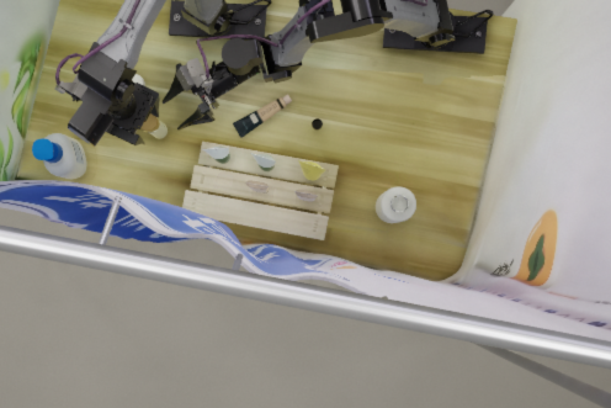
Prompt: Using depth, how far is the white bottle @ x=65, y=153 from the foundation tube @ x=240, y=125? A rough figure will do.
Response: 0.4 metres

